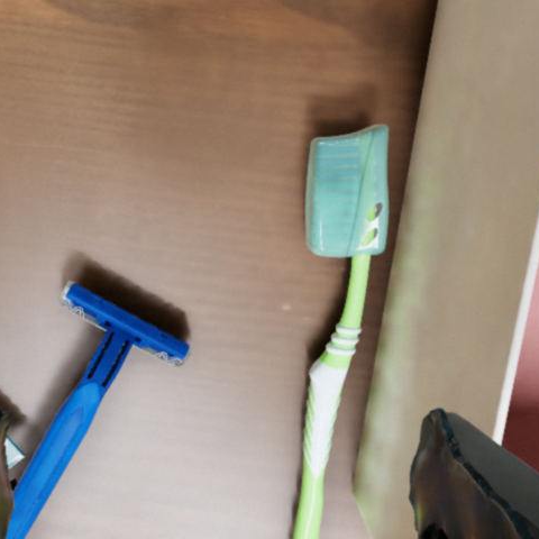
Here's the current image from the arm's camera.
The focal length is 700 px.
From the wrist camera view, how far is point (38, 521) from the fingertips? -> 16.4 cm.
Depth reading at the blue razor @ (118, 340)? -> 21.5 cm.
How far off is point (294, 255) from the hand's fingertips? -> 13.2 cm.
How far must the arm move sideways so the gripper is aligned with the blue razor @ (118, 340)? -> 2.8 cm left.
